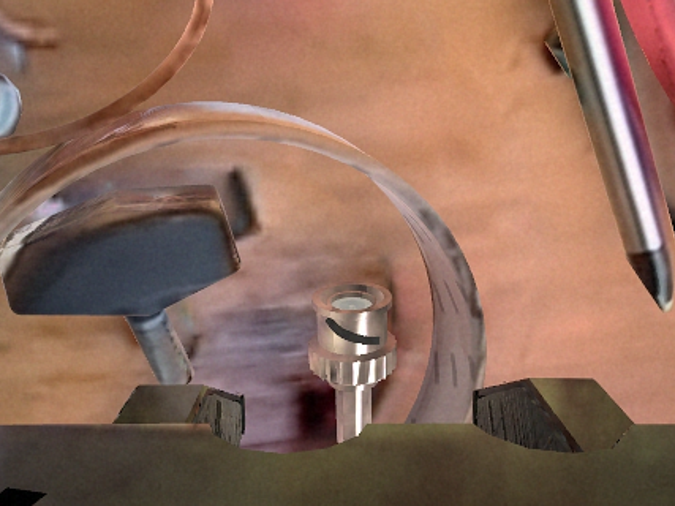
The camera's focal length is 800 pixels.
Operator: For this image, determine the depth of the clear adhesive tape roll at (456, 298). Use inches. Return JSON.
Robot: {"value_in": 5.0}
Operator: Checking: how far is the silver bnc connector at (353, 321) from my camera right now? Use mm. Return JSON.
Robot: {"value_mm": 126}
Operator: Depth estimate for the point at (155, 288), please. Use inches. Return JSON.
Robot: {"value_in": 4.6}
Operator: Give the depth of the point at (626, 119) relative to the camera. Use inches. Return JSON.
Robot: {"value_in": 4.9}
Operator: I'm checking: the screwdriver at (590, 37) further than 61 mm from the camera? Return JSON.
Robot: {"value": true}
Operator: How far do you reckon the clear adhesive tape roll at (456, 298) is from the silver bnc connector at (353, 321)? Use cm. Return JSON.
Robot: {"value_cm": 1.7}
